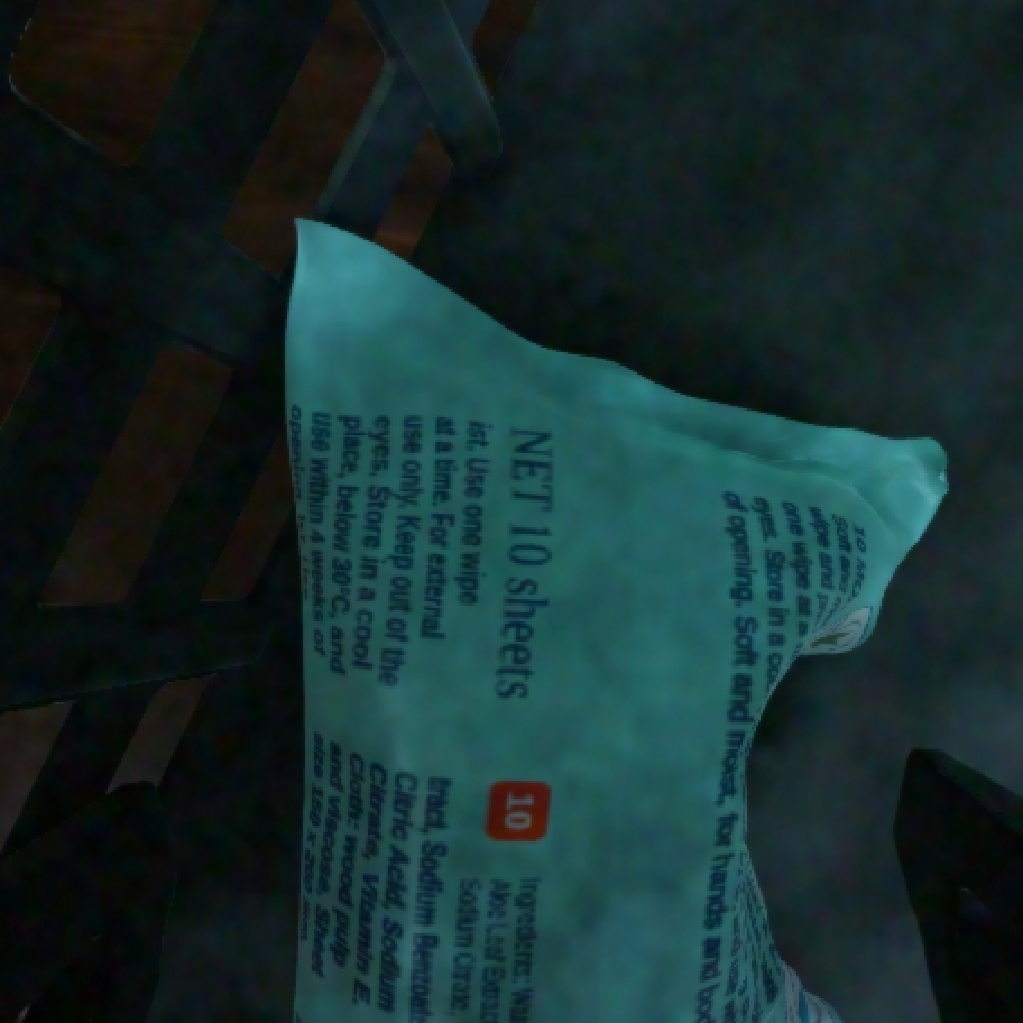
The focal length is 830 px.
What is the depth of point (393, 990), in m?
0.066
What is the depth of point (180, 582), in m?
0.088
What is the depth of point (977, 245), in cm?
12.3
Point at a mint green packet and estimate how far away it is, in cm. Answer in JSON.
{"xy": [557, 678], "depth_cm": 6.6}
